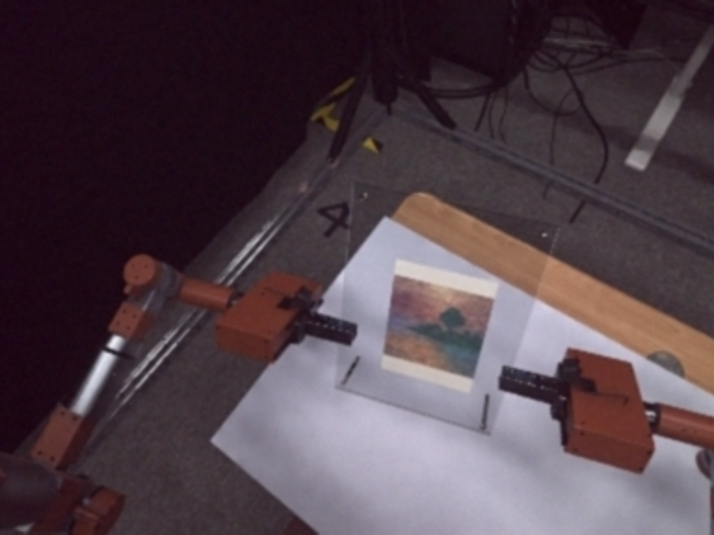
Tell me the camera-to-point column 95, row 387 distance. Point column 95, row 387 sits about 0.64 m away.
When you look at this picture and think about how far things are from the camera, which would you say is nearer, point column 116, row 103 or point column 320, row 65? point column 116, row 103
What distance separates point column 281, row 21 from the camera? Somewhere near 1.35 m.
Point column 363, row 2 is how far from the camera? The camera is 1.53 m from point column 363, row 2.
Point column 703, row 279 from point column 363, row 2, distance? approx 1.45 m
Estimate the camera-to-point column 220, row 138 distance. That's 1.39 m.
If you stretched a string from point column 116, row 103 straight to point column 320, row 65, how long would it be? Best guess: 0.73 m.
